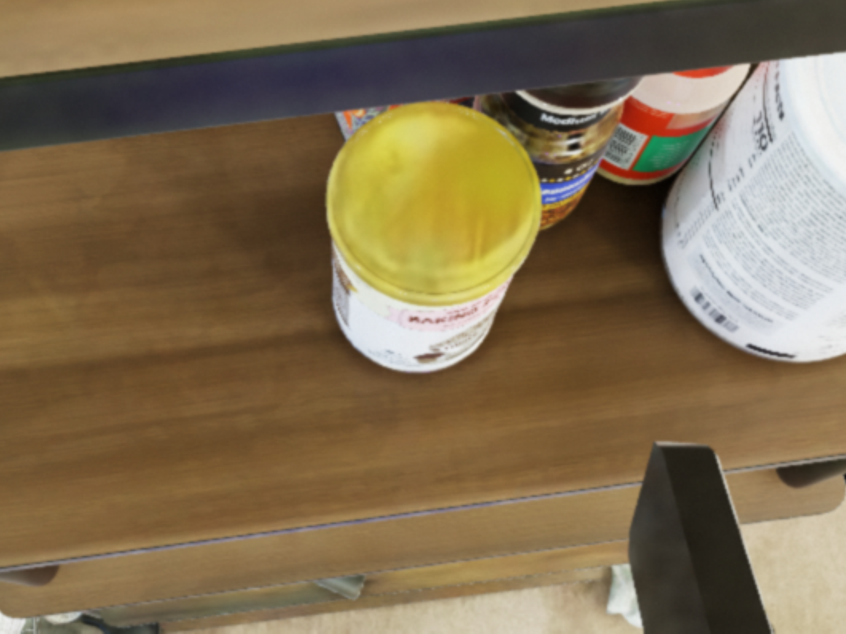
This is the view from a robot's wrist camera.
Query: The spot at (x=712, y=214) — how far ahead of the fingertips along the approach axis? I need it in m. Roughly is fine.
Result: 0.22 m
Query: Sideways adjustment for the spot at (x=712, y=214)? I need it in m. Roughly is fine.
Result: 0.14 m to the right
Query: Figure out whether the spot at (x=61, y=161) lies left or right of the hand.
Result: Left
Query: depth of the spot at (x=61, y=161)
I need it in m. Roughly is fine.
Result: 0.46 m
